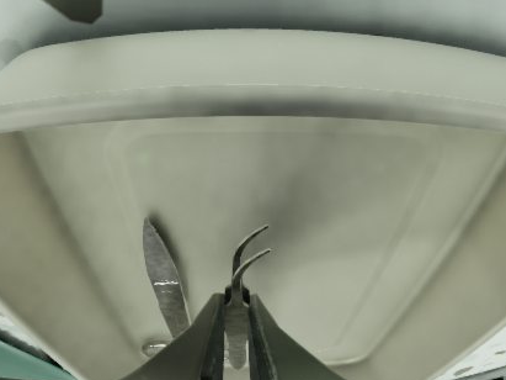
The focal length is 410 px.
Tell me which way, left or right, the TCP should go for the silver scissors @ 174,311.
Left
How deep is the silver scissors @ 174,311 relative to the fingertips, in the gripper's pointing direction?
12 millimetres
